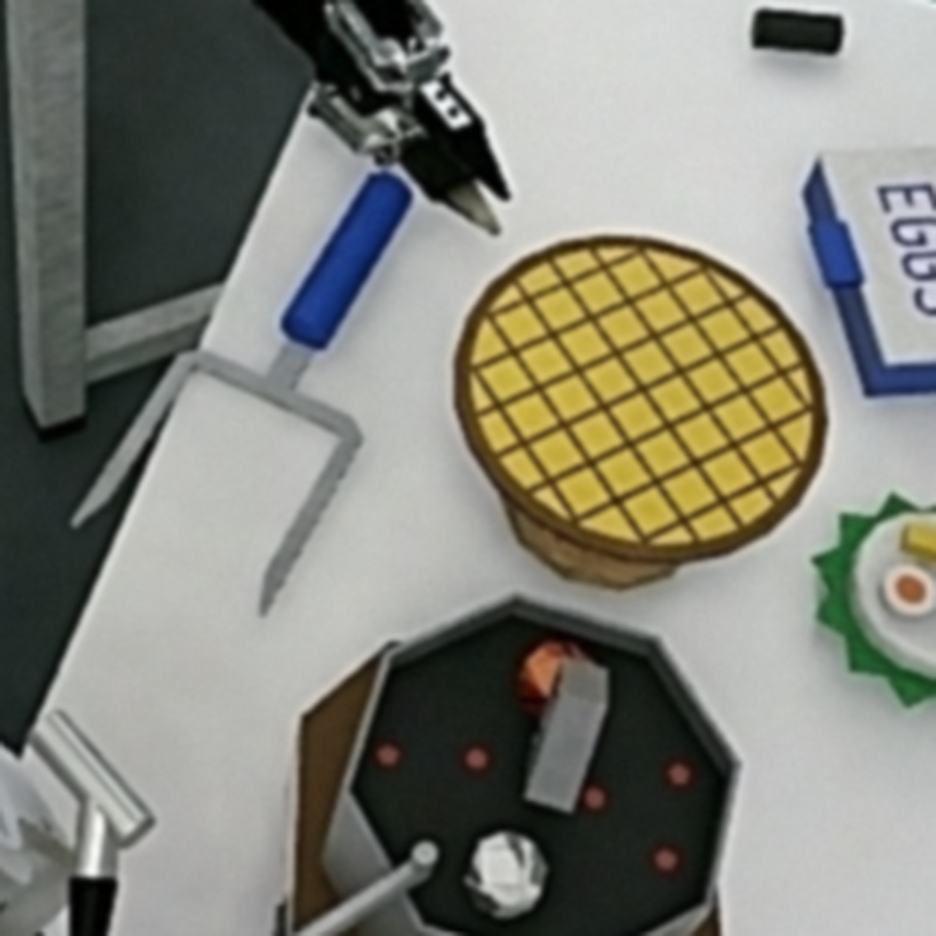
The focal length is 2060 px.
Operator: Work out how far the fork at (313, 320) is from the camera's viewpoint.
A) 22.2 inches
B) 13.2 inches
C) 37.2 inches
Robot: C)
Operator: Edge to edge, how wide is the round yellow disc at (622, 362)?
A) 3.6 inches
B) 6.3 inches
Robot: B)
